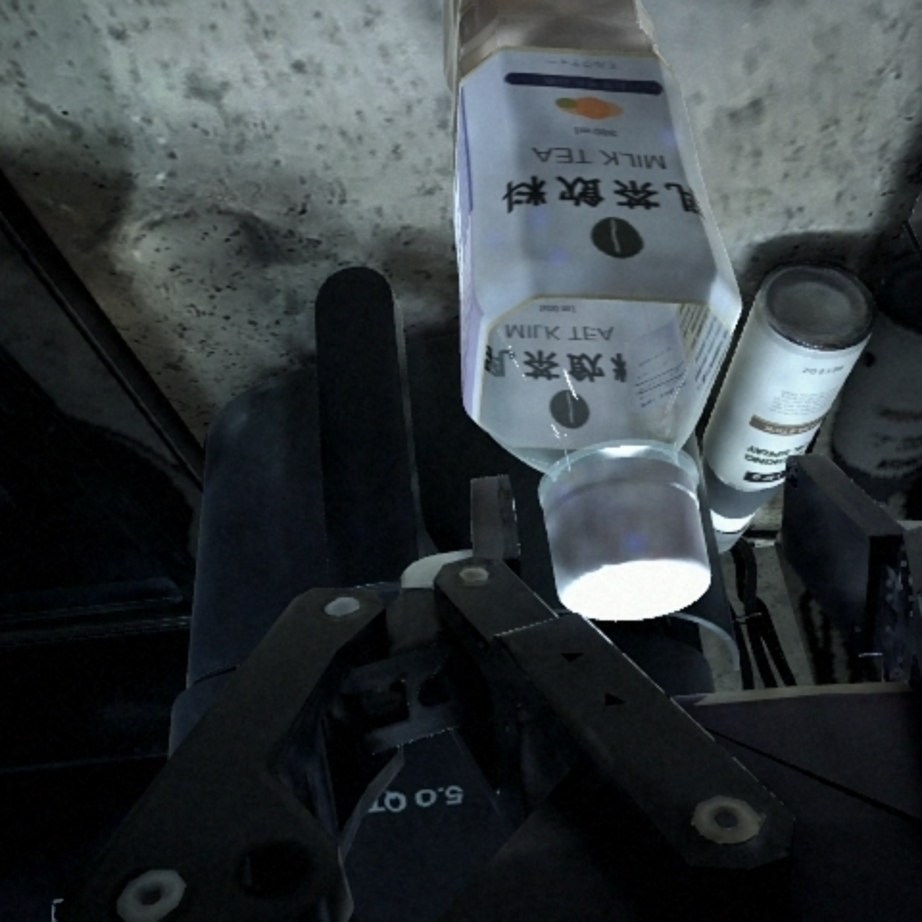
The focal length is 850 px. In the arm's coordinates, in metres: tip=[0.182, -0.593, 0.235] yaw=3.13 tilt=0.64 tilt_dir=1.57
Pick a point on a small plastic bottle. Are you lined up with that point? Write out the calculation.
Small plastic bottle: at (554, 358)
Going straight down, the gripper lands at: (558, 69)
Error right in the picture ≈ -0.015 m
Error up in the picture ≈ 0.017 m, after correcting for the viewing angle (in raw pixels, the point is below the landing spot)
Picture right, in the arm's axes = (cos(yaw), sin(yaw)) = (cos(3.13), sin(3.13)) = (-1.000, 0.012)
Picture up, in the arm's axes = (-sin(yaw), cos(yaw)) = (-0.012, -1.000)
Move = error right * picture right + error up * picture up = -0.015 * (-1.000, 0.012) + 0.017 * (-0.012, -1.000) = (0.015, -0.017) m
Target = tip + move = (0.182, -0.593) + (0.015, -0.017) = (0.197, -0.610) m
Length of the move = sqrt(0.015^2 + (-0.017)^2) = 0.023 m
Lined up (within 0.02 m)? 0.023 >= 0.02, so no
